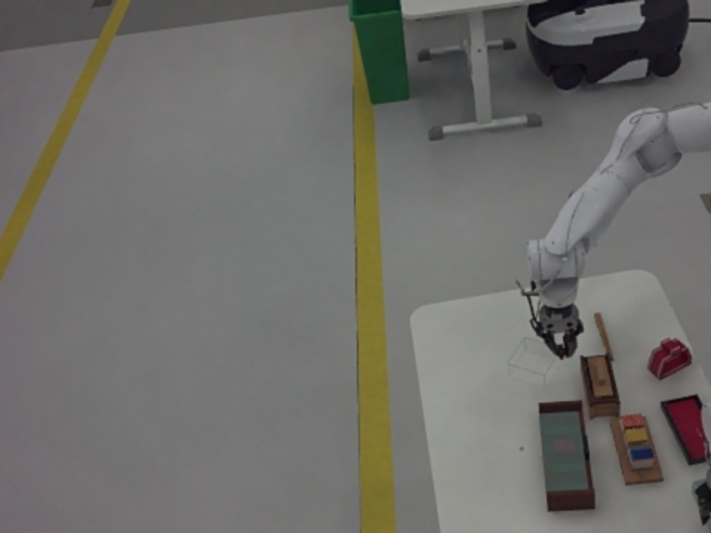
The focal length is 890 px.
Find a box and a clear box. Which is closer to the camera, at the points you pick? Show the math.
Box: at (568, 458), depth ≈ 171.7 cm
Clear box: at (528, 357), depth ≈ 197.4 cm
Comparison: 171.7 < 197.4
Closer to the camera: box
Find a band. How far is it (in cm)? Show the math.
Location: (659, 359)
Opposite edges: (647, 368), (686, 347)
Span in the image = √((686 - 647)² + (368 - 347)²) = 44 px
Actual span ≈ 9.4 cm
Depth = focal length · actual span / span in the image = 890 · 9.4 / 44 = 190.1 cm
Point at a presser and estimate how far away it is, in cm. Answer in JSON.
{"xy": [597, 373], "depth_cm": 181.8}
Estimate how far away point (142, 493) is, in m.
2.647
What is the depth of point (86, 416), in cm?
291.3
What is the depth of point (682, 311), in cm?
299.6
